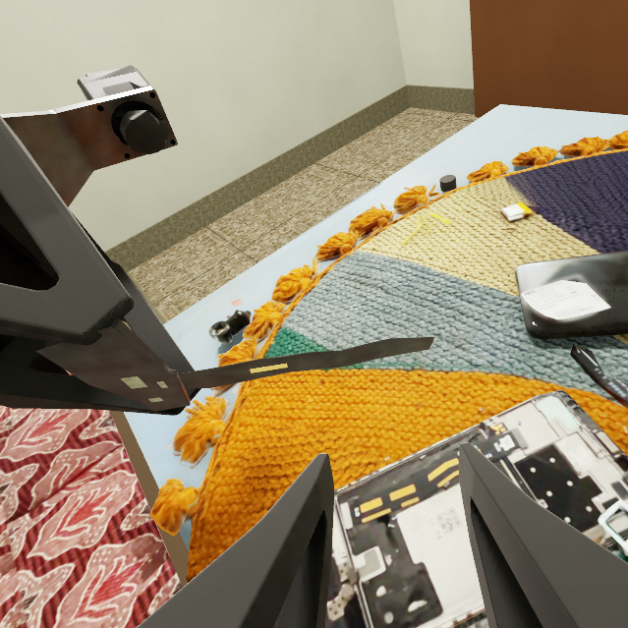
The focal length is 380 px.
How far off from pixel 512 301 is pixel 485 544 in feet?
0.603

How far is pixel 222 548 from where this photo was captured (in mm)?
185

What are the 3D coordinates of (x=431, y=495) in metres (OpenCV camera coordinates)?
(0.057, 0.086, 0.157)

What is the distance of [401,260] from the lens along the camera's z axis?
0.299 m

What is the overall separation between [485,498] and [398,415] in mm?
131

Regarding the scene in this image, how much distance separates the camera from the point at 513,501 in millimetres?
62

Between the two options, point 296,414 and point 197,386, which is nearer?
point 197,386

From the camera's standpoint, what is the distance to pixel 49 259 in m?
0.111

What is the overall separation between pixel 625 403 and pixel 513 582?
5.25 inches

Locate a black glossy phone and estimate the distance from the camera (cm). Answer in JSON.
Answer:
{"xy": [600, 282], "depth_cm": 19.6}

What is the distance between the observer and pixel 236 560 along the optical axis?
6.1 centimetres

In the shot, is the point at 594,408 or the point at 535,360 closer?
the point at 594,408

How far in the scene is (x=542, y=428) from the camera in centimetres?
15.6

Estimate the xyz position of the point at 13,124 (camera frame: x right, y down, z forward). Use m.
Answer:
(-0.102, -0.065, 0.173)

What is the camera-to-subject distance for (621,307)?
0.177 meters

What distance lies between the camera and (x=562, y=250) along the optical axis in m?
0.240

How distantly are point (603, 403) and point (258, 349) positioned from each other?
226 millimetres

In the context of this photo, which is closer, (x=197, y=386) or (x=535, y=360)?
(x=197, y=386)
